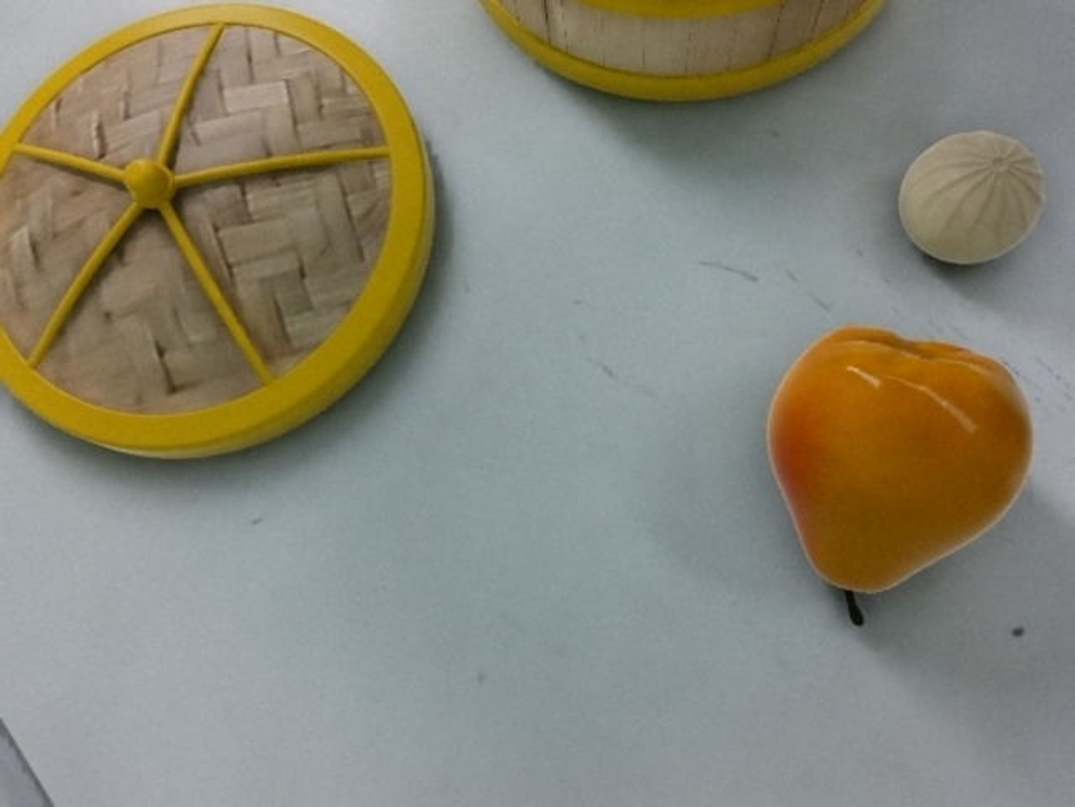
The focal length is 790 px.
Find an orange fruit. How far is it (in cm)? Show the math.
Position in the image: (892, 422)
Opposite edges: (793, 518), (999, 362)
Size in the image = sqrt((999 - 793)^2 + (518 - 362)^2) = 258 px
Physical size ≈ 8.2 cm
Depth = focal length * physical size / size in the image = 790 * 8.2 / 258 = 25.1 cm
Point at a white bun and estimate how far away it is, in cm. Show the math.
Position in the image: (980, 209)
Opposite edges: (971, 133), (971, 263)
Size in the image = 263 - 133 = 130 px
Physical size ≈ 4.9 cm
Depth = focal length * physical size / size in the image = 790 * 4.9 / 130 = 29.8 cm
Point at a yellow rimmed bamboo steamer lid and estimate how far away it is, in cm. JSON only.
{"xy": [205, 180], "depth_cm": 33.2}
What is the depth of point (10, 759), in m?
0.321
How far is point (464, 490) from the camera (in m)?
0.325
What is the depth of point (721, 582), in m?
0.304
